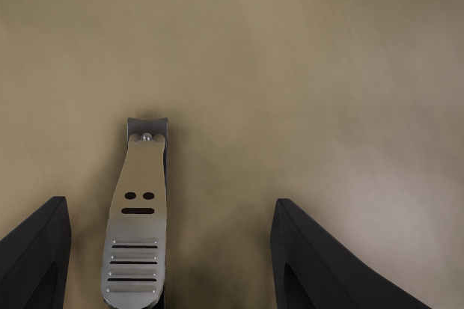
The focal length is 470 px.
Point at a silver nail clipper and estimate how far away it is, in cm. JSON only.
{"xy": [144, 260], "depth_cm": 7.5}
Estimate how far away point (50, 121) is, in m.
0.124
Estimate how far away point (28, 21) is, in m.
0.129
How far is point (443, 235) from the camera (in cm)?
12.2
